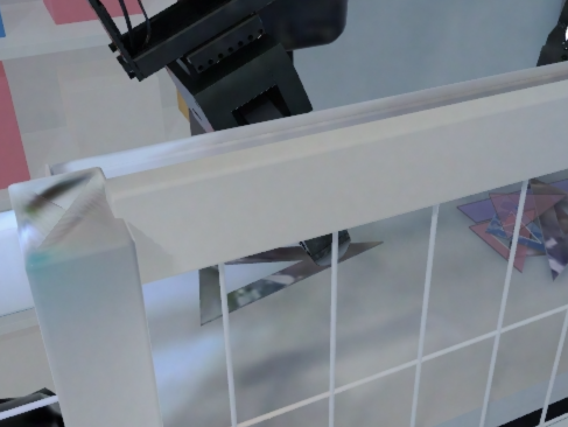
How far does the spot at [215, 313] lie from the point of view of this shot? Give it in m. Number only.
0.44

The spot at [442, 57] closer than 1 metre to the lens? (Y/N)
N

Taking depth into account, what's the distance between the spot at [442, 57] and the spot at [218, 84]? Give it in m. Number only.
1.43

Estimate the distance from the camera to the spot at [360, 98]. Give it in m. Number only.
2.13

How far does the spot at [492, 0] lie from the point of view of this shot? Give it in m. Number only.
1.48

